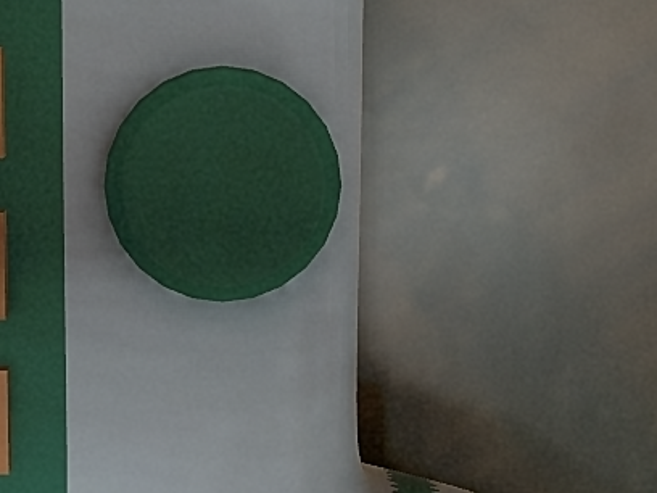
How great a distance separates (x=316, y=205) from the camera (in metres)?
0.135

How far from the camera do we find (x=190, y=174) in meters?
0.134

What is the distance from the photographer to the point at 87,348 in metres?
0.139

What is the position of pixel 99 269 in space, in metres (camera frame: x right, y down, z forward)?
(-0.026, 0.003, 0.137)

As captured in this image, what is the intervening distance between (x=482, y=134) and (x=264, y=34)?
5.6 centimetres

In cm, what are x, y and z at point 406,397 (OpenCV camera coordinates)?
(1.1, 2.2, 18.9)

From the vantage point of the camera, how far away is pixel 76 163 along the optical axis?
135 millimetres

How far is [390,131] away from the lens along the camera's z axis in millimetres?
182

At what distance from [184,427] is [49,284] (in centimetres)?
2.3

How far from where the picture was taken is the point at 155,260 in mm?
134

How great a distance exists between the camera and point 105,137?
13.5 cm

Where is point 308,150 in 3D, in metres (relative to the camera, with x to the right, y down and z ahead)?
(-0.002, -0.010, 0.134)

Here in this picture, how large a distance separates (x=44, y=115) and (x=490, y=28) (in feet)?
0.243

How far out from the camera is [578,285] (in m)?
0.189

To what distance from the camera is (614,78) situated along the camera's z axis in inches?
7.25
